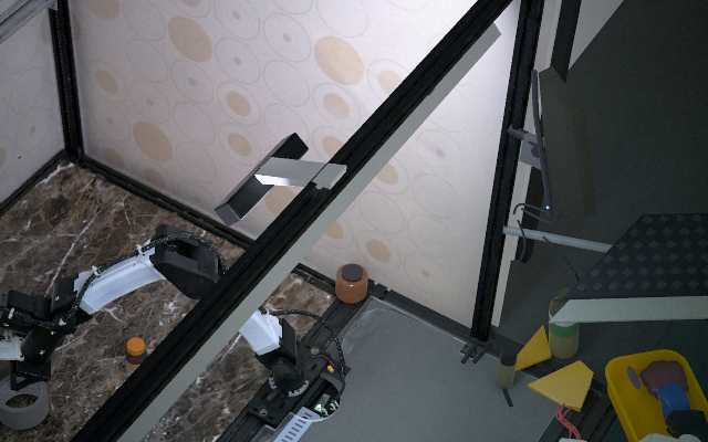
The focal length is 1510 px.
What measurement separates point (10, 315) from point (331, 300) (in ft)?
2.25

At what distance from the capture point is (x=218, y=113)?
303.0cm

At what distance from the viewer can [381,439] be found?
9.240 feet

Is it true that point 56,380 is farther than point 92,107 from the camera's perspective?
No

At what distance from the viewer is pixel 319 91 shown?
2.82 meters

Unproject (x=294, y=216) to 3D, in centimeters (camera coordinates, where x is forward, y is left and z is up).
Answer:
(189.9, 7.4, 0.6)

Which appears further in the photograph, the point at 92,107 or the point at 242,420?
the point at 92,107

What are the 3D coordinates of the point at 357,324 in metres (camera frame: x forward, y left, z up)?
(3.003, -0.008, -0.206)

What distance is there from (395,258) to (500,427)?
403mm

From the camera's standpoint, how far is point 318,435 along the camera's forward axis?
2816mm

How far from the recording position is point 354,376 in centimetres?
291.4

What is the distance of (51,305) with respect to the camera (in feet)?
8.77

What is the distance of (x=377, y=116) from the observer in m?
2.02

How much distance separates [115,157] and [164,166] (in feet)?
0.47

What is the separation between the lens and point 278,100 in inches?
114.15

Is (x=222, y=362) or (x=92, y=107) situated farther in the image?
(x=92, y=107)

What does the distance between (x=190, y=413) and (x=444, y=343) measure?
0.52 m
